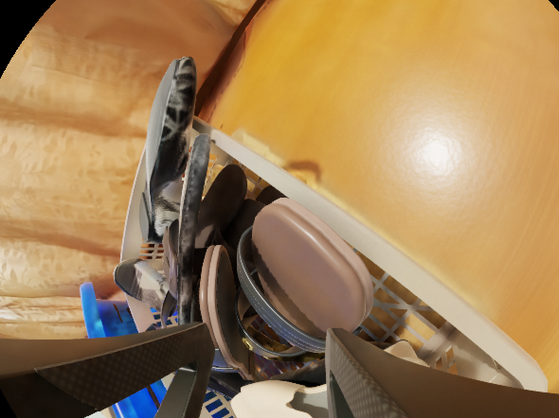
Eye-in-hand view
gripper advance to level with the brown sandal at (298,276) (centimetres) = 4.7
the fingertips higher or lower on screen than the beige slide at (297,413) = higher
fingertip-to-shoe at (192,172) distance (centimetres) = 11.4
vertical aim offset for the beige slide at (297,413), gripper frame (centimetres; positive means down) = 12.1
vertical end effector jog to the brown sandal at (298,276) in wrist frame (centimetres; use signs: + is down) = -0.7
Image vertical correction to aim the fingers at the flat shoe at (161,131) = up
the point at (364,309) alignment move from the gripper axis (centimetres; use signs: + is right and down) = 3.7, -0.1
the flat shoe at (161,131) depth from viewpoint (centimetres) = 13.9
